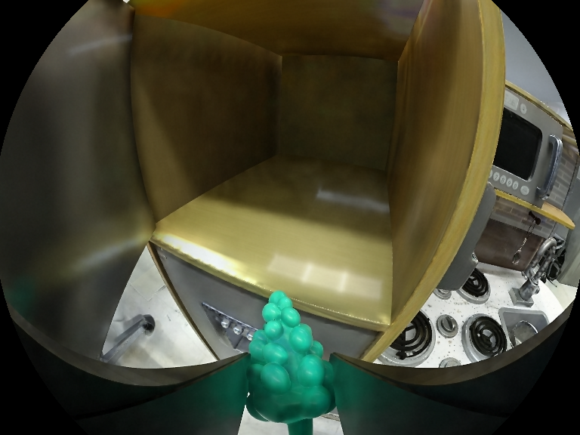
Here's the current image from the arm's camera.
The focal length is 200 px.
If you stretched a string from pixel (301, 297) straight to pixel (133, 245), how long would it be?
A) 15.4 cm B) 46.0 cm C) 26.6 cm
A) 15.4 cm
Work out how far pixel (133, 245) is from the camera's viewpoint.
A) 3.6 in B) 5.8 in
B) 5.8 in
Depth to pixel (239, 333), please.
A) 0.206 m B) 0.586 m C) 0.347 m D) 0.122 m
A) 0.206 m
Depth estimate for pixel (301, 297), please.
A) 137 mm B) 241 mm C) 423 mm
A) 137 mm
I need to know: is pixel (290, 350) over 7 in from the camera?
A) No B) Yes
A) No
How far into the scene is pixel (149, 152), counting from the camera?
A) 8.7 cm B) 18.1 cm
B) 18.1 cm
